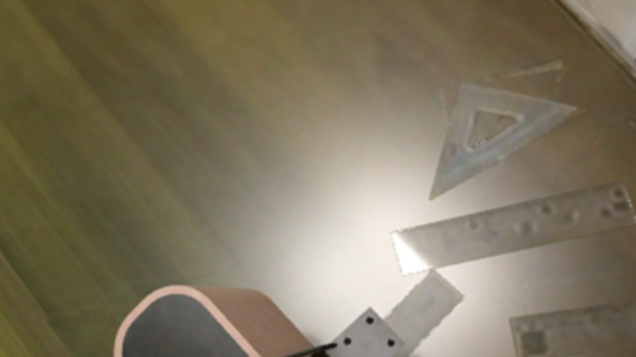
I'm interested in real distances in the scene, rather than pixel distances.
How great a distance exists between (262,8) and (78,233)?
0.20 metres

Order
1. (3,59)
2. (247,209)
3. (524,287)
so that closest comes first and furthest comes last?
(524,287) → (247,209) → (3,59)

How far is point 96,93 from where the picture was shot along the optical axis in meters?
0.70

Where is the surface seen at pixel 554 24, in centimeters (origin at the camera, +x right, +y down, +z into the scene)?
(16.5, -10.7, 66.1)

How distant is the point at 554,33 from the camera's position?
660 millimetres

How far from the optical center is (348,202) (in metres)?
0.66

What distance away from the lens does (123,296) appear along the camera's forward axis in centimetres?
66.9

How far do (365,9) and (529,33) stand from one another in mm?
118

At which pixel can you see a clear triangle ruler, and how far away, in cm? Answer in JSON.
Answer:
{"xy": [524, 132], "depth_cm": 64.6}

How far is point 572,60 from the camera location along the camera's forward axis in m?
0.65

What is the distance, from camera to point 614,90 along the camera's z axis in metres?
0.65

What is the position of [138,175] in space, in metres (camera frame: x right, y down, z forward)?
(-0.124, -0.002, 0.685)

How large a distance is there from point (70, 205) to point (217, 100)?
123 mm

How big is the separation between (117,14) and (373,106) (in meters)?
0.20

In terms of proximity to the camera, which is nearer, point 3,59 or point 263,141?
point 263,141

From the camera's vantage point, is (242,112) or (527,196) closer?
(527,196)

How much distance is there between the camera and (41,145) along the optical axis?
2.299ft

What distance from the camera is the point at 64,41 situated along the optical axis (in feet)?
2.35
